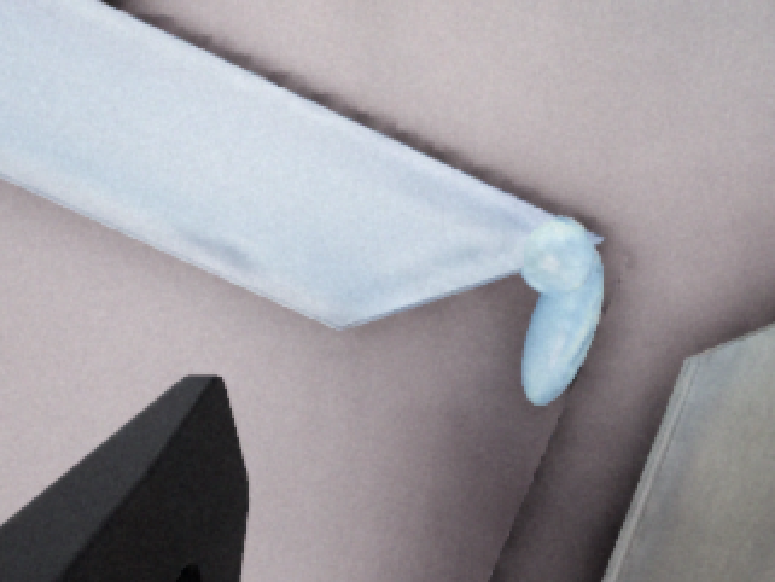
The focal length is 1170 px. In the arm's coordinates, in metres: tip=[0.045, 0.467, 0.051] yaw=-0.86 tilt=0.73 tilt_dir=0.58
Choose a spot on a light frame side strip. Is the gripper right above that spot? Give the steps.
Light frame side strip: pixel (744, 418)
Spot straight below the gripper: (486, 392)
Gap right in the image ≈ 0.039 m
Gap up in the image ≈ -0.003 m
Image right, in the arm's axes = (cos(yaw), sin(yaw)) = (cos(-0.86), sin(-0.86)) = (0.652, -0.758)
Image up, in the arm's axes = (-sin(yaw), cos(yaw)) = (0.758, 0.652)
Move = gap right × image right + gap up × image up = 0.039 × (0.652, -0.758) + (-0.003) × (0.758, 0.652) = (0.023, -0.032) m
Goal = tip + move = (0.045, 0.467) + (0.023, -0.032) = (0.068, 0.435) m
Length of the move = √(0.023² + (-0.032)²) = 0.039 m
Lined up (within 0.02 m)? 0.039 ≥ 0.02, so no
